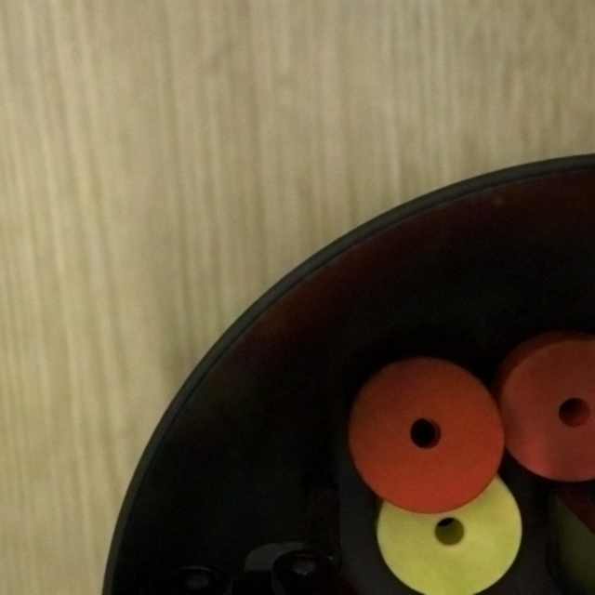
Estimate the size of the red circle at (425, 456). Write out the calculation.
True size ≈ 3.6 cm
Endpoints: (425, 357), (425, 514)
Apparent size = 514 − 357 = 157 px
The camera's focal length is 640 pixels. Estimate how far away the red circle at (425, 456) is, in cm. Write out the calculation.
Distance = focal length × true size ÷ apparent size = 640 × 3.6 ÷ 157 = 14.7 cm
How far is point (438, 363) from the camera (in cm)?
15.0
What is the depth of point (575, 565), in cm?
14.0
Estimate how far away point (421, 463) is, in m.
0.146
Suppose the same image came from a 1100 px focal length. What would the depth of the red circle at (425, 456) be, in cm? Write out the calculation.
Distance = focal length × true size ÷ apparent size = 1100 × 3.6 ÷ 157 = 25.2 cm
